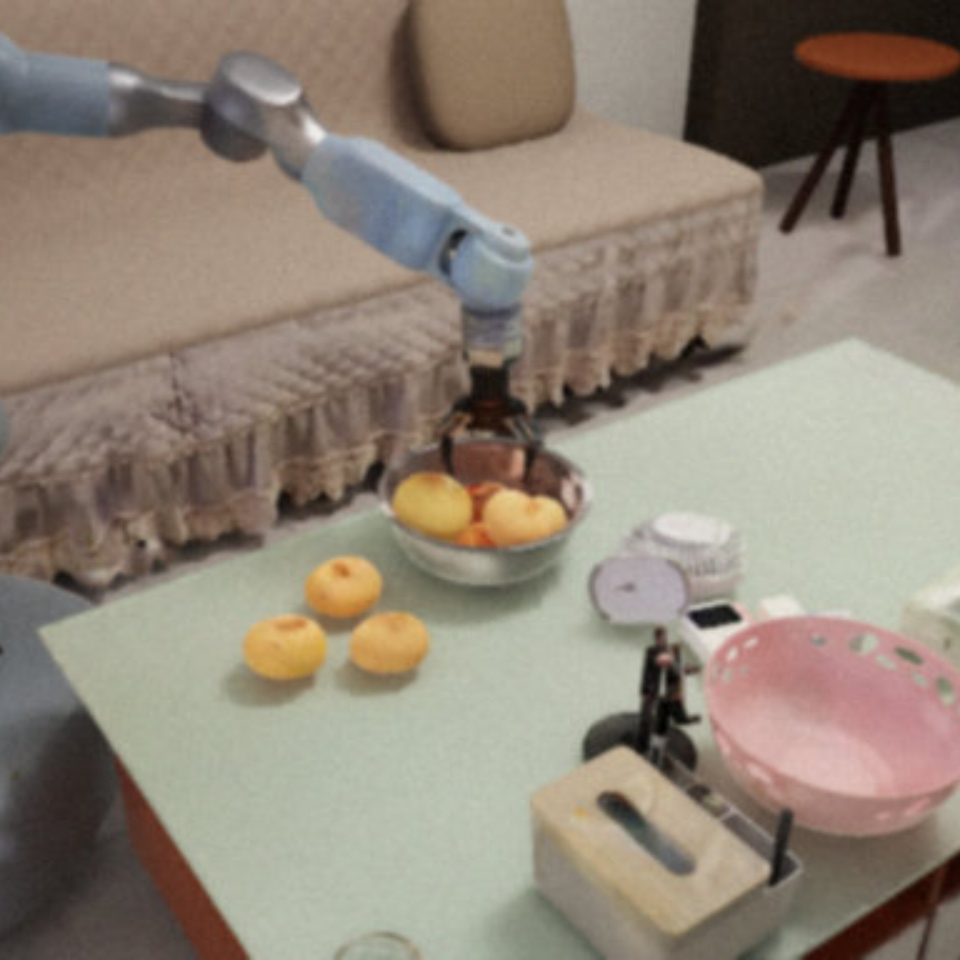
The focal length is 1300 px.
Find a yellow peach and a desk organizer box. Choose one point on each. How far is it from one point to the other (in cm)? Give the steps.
Yellow peach: pixel (263, 653), depth ≈ 140.2 cm
Desk organizer box: pixel (598, 856), depth ≈ 108.7 cm
Difference across the image ≈ 34.1 cm
Depth difference = 140.2 - 108.7 = 31.5 cm
Distance = √(difference across the image² + depth difference²) = √(34.1² + 31.5²) = 46.4 cm
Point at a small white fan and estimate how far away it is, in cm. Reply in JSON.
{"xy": [646, 576], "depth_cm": 147.8}
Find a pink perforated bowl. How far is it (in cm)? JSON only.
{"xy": [888, 768], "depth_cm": 129.3}
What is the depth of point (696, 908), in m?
1.039
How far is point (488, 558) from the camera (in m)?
1.526
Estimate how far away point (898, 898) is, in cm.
140.9
